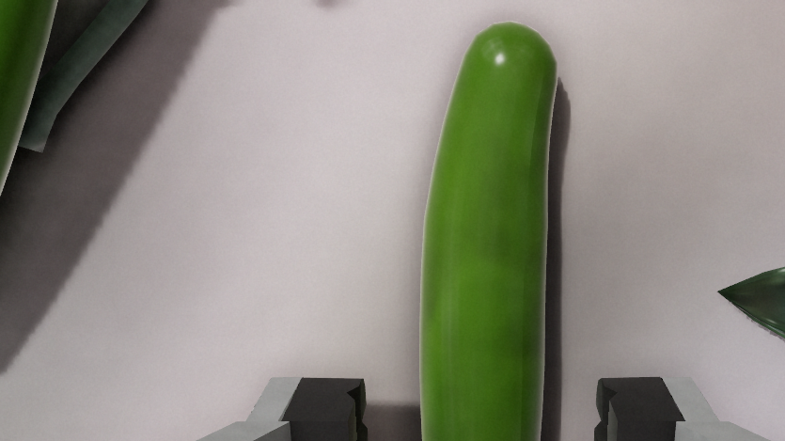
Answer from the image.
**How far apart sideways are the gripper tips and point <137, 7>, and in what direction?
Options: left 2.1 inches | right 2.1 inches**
left 2.1 inches

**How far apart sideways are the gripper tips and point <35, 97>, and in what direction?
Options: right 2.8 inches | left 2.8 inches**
left 2.8 inches

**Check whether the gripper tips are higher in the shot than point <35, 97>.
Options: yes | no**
no

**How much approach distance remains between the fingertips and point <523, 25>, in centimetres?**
0.7 centimetres

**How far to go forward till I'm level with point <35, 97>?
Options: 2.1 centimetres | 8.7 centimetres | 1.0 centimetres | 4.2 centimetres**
1.0 centimetres

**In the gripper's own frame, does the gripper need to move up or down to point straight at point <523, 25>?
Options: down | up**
up

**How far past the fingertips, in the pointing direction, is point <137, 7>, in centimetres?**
1.2 centimetres

